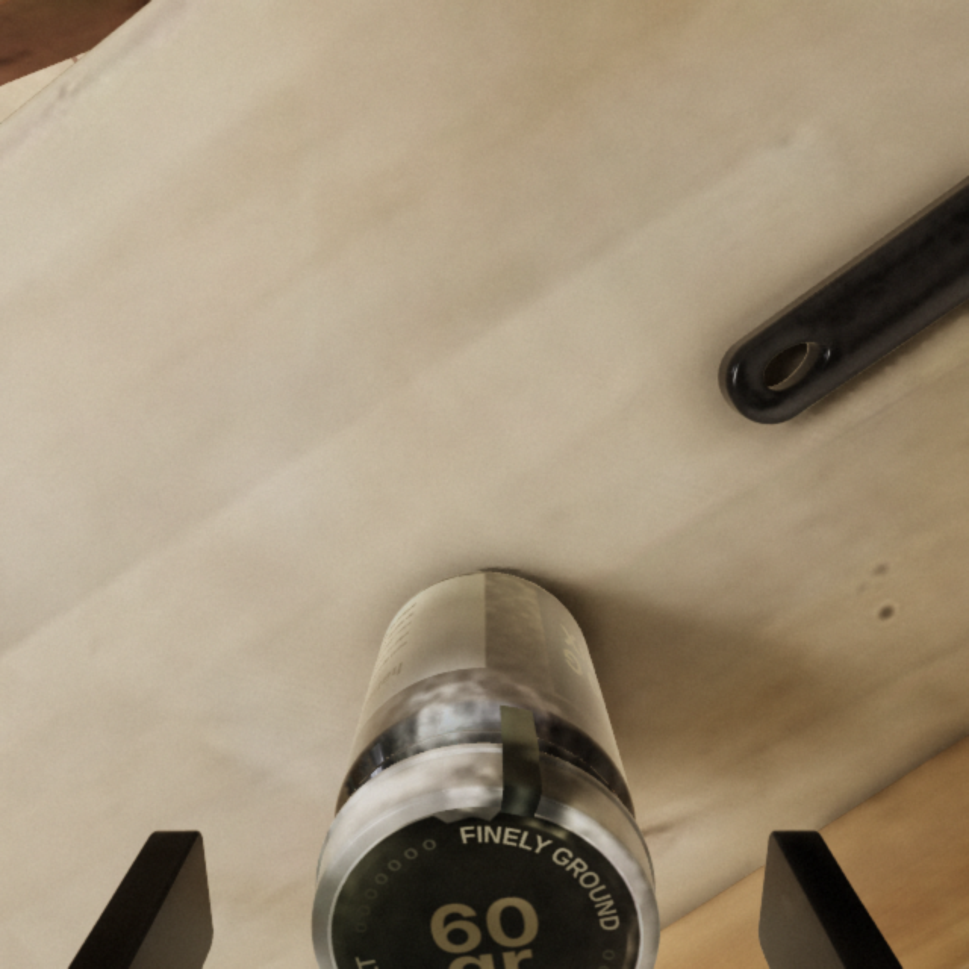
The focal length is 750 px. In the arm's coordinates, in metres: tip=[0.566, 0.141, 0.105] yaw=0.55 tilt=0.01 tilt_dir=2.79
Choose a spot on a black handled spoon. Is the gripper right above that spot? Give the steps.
Black handled spoon: pixel (937, 246)
Spot straight below the gripper: (486, 641)
Error right in the picture: about 0.095 m
Error up in the picture: about 0.096 m
Picture right, in the arm's axes = (cos(yaw), sin(yaw)) = (cos(0.55), sin(0.55)) = (0.853, 0.523)
Picture up, in the arm's axes = (-sin(yaw), cos(yaw)) = (-0.523, 0.853)
Move = error right * picture right + error up * picture up = 0.095 * (0.853, 0.523) + 0.096 * (-0.523, 0.853) = (0.031, 0.132) m
Goal = tip + move = (0.566, 0.141) + (0.031, 0.132) = (0.597, 0.273) m
Length of the move = sqrt(0.031^2 + 0.132^2) = 0.136 m
Lined up (within 0.02 m)? 0.136 >= 0.02, so no
